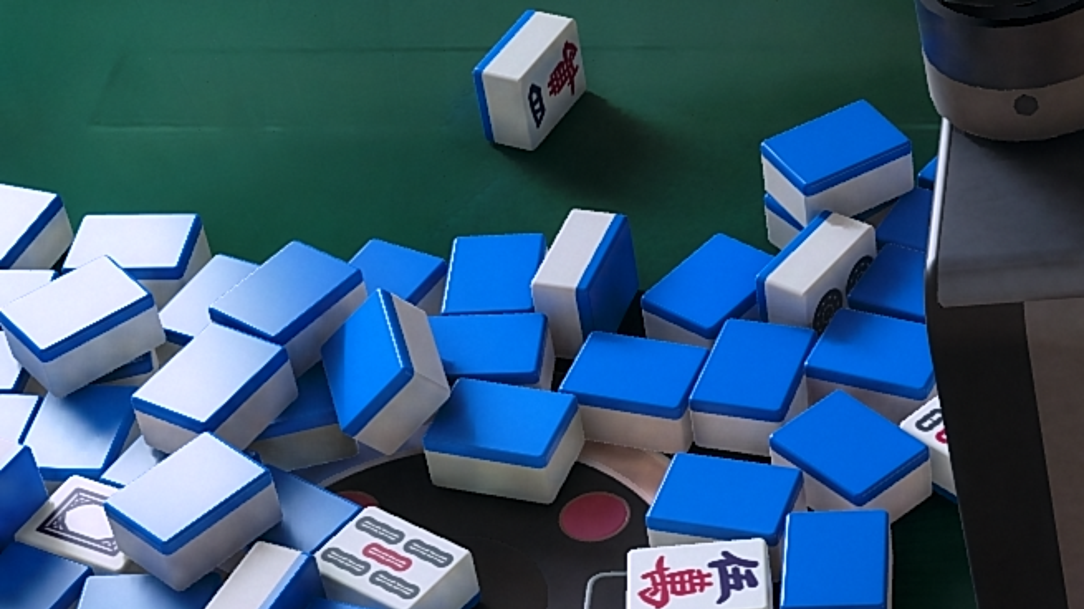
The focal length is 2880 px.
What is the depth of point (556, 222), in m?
1.098
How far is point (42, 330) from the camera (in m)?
1.003
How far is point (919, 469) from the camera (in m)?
0.963
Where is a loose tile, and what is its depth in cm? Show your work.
Pixel: (394, 364)
Edge pixels: (337, 418), (430, 326)
Span in pixels = sqrt((430 - 337)**2 + (418 - 326)**2) = 131 px
Physical span ~ 4.8 cm
Distance = focal length * physical span / span in pixels = 2880 * 4.8 / 131 = 105.5 cm
